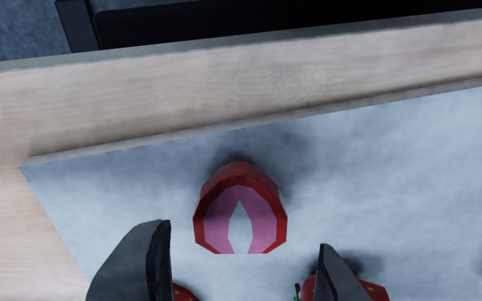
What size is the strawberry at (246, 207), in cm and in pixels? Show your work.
Real size ≈ 3.8 cm
Edge pixels: (194, 207), (286, 207)
Apparent size = 286 - 194 = 92 px
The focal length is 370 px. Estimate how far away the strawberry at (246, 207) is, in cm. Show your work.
Depth = focal length × real size / apparent size = 370 × 3.8 / 92 = 15.3 cm
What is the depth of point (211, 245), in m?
0.165
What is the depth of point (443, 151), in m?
0.161
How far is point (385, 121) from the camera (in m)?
0.154
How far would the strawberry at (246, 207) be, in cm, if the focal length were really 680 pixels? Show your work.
Depth = focal length × real size / apparent size = 680 × 3.8 / 92 = 28.1 cm
